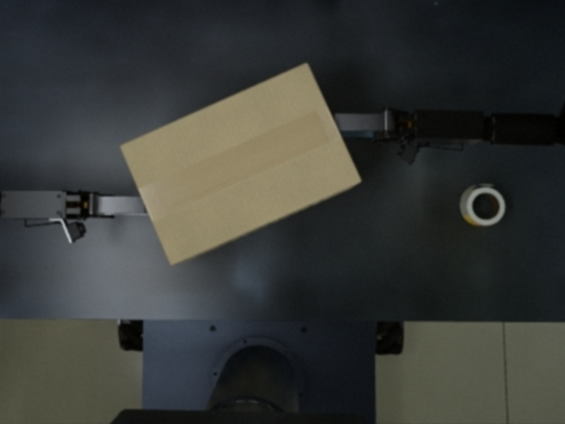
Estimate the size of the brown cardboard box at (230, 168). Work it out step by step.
Physical span ~ 28.4 cm
Endpoints: (145, 206), (334, 122)
Span in the image = sqrt((334 - 145)**2 + (206 - 122)**2) = 207 px
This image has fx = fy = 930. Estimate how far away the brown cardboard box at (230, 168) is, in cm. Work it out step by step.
Depth = focal length * physical span / span in the image = 930 * 28.4 / 207 = 127.6 cm
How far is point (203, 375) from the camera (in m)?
1.918
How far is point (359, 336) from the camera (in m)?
1.906
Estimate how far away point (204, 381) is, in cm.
191.6
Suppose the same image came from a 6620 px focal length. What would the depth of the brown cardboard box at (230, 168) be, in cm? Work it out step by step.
Depth = focal length * physical span / span in the image = 6620 * 28.4 / 207 = 908.3 cm
